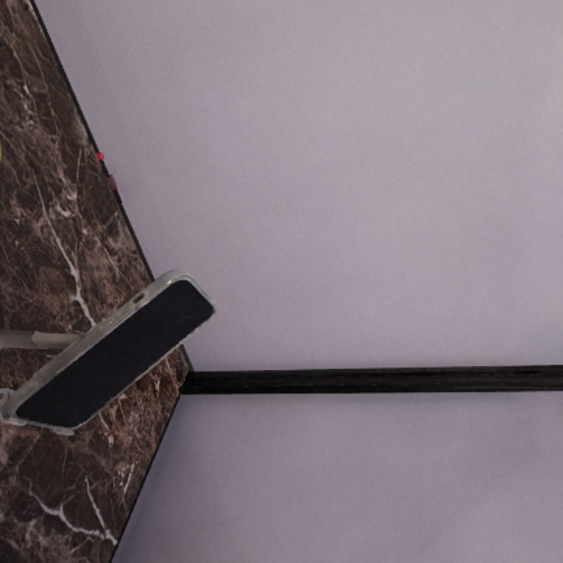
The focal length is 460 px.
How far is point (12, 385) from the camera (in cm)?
43.5
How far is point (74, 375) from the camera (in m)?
0.321
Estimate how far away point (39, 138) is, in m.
0.488
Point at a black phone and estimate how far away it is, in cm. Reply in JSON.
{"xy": [162, 322], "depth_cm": 34.6}
